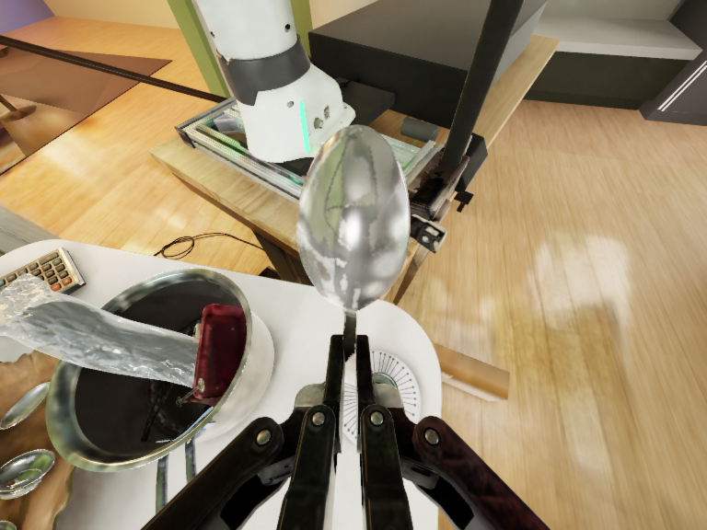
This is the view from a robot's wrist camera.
<question>Compute the norm of the vector from the spot at pixel [570, 326] to the clear plastic strip at [40, 320]. Measure in m. Leave out the unit.</question>
<answer>1.508</answer>
<question>How far back from the lens is the brown carton at [492, 377]? Measure in m. Leave out the unit.</question>
<answer>0.822</answer>
<question>Any idea how far the teaspoon at [355, 260] is from the brown carton at [492, 377]? Measure in m. Leave out the unit.</question>
<answer>0.979</answer>
